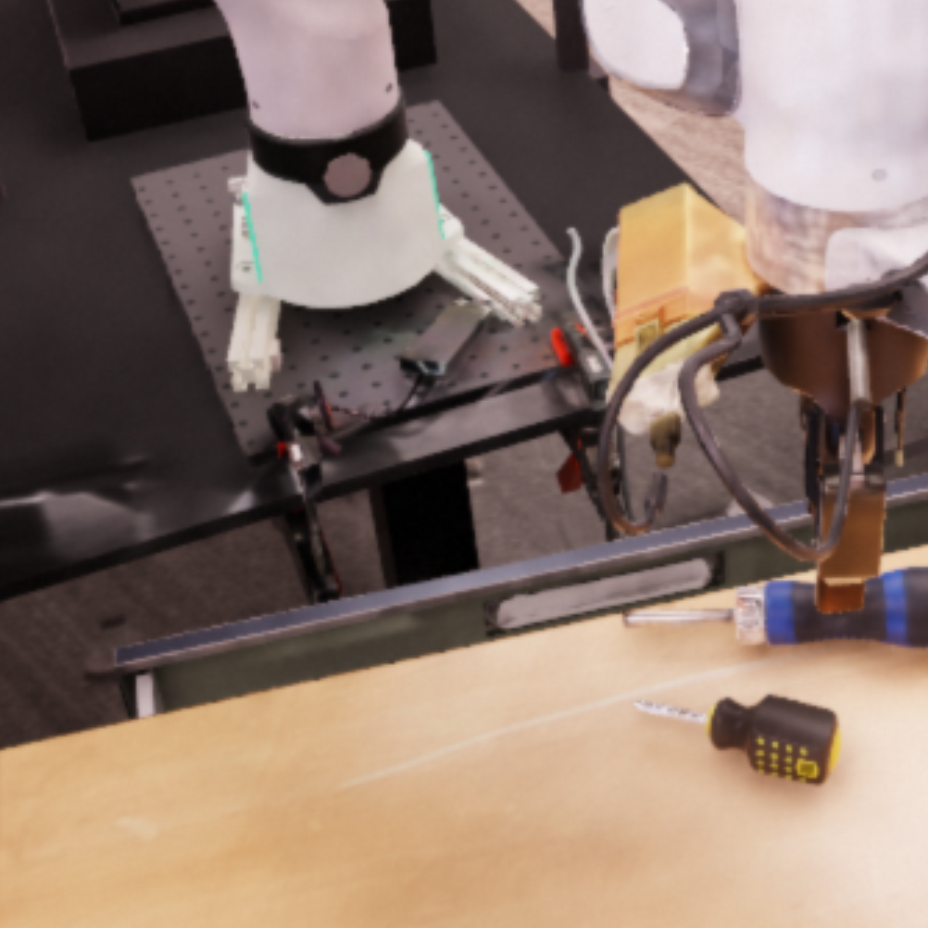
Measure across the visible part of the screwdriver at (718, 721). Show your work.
Physical size: about 9.9 cm
Edges: (633, 700), (838, 751)
Size in the image = sqrt((838 - 633)^2 + (751 - 700)^2) = 211 px
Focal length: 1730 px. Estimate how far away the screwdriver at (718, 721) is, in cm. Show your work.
Depth = focal length * physical size / size in the image = 1730 * 9.9 / 211 = 81.2 cm
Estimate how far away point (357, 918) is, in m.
0.757
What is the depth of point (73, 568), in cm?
118.3
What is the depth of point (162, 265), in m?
1.478
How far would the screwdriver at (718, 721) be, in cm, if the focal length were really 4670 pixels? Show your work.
Depth = focal length * physical size / size in the image = 4670 * 9.9 / 211 = 219.1 cm
